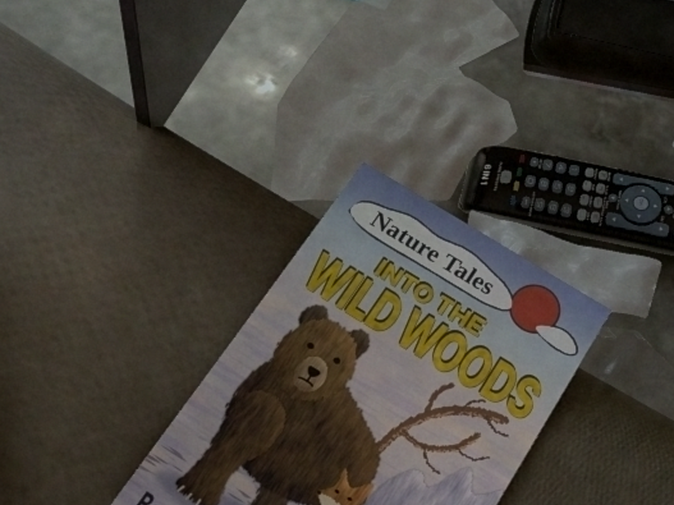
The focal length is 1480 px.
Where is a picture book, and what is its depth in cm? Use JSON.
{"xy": [467, 348], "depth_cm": 73.0}
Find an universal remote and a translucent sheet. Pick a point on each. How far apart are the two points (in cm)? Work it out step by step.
Universal remote: at (565, 184), depth ~ 91.7 cm
Translucent sheet: at (379, 54), depth ~ 97.5 cm
Difference in the image plane ~ 14.7 cm
Depth difference = 97.5 - 91.7 = 5.8 cm
Straight-line distance = sqrt(difference in the image plane**2 + depth difference**2) = sqrt(14.7**2 + 5.8**2) = 15.8 cm
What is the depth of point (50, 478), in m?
0.709
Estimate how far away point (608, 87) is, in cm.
69.0
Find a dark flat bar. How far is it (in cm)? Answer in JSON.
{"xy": [634, 74], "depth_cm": 68.0}
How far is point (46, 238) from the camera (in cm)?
73.6
